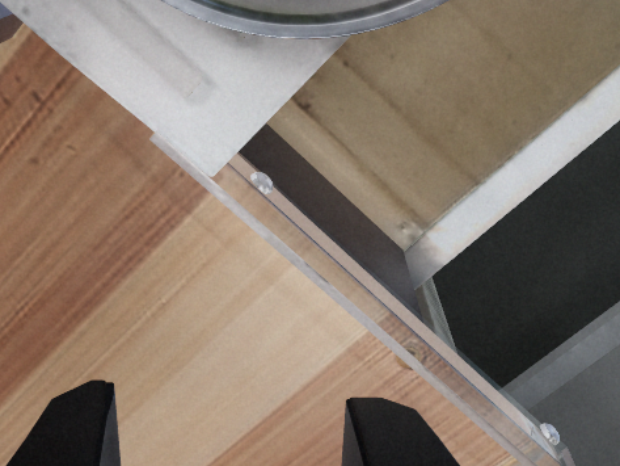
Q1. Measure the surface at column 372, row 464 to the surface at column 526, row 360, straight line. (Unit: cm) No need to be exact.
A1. 75cm

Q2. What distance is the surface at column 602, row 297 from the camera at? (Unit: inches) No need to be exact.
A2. 32in

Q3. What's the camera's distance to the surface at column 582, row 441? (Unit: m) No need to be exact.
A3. 0.56m

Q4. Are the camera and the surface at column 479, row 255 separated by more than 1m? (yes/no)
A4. No

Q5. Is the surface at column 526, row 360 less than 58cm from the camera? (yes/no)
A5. No

